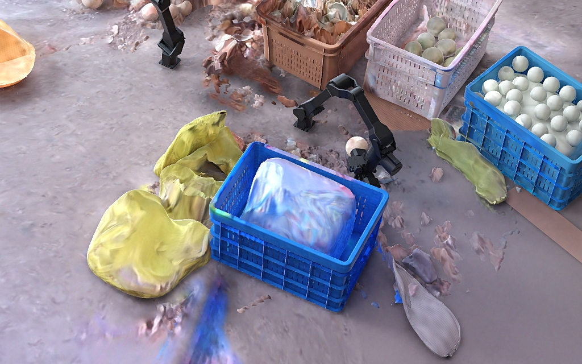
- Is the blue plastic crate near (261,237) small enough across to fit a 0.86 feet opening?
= No
